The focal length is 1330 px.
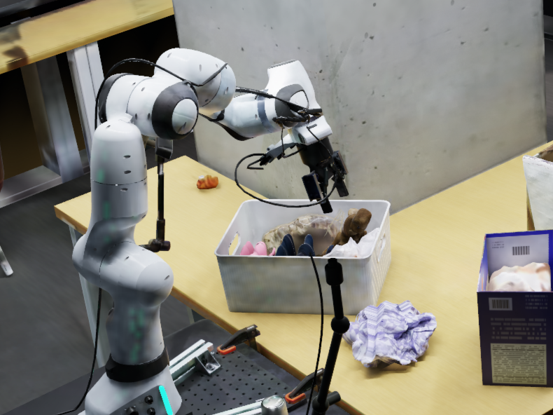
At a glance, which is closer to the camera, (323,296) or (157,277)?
(157,277)

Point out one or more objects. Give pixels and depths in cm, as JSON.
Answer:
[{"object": "blue box", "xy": [514, 341], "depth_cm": 276.2}]

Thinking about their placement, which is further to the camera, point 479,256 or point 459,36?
point 459,36

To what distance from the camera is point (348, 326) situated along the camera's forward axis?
7.614 feet

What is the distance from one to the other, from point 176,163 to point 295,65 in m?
1.198

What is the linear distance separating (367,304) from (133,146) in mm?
841

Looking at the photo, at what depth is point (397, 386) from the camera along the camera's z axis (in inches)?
112.79

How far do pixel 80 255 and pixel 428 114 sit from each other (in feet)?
4.099

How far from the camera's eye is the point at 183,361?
2958mm

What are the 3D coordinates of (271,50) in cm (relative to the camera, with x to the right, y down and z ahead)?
(-1.4, -40.8, 346.6)

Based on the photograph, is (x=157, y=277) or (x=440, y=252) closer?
(x=157, y=277)

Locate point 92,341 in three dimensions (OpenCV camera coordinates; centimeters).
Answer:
(-64.2, 46.4, 461.2)

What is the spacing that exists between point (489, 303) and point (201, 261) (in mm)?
980

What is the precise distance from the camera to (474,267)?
3274 millimetres

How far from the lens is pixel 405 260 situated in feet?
10.983

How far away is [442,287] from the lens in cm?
321.0

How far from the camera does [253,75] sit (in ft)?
11.771

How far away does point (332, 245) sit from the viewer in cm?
319.5
